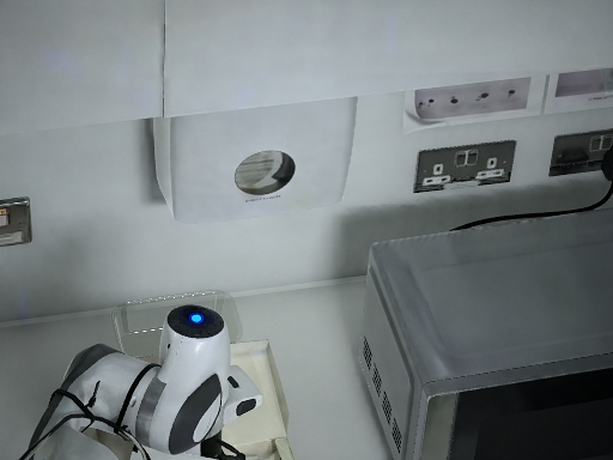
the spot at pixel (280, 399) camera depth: 3.26 m
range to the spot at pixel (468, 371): 3.16 m
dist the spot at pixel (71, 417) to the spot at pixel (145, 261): 0.70 m
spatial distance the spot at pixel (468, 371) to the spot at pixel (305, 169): 0.35 m
